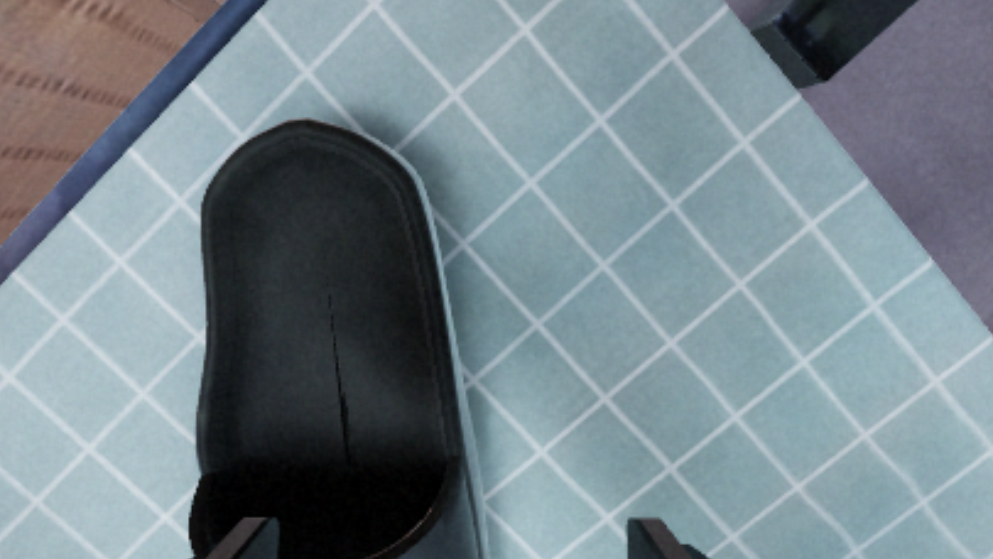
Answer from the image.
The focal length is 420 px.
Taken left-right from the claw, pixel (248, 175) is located 7.2 cm to the left.
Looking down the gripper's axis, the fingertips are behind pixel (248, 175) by 3.4 cm.
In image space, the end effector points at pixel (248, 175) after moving up.
